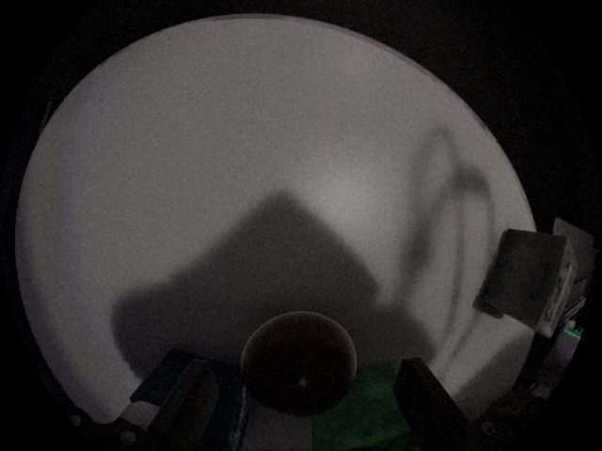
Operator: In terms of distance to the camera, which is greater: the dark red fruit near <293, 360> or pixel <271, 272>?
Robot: The more distant is pixel <271, 272>.
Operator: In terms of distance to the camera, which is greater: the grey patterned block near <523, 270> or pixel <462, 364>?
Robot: The more distant is pixel <462, 364>.
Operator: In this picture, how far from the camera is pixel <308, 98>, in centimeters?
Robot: It's about 9.2 centimeters away.
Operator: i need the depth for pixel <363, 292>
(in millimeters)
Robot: Pixel <363, 292> sits about 100 millimeters away.
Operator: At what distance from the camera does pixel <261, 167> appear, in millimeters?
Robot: It's 95 millimeters away.
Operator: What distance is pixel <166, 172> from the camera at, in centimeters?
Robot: 9.5 centimeters, roughly.
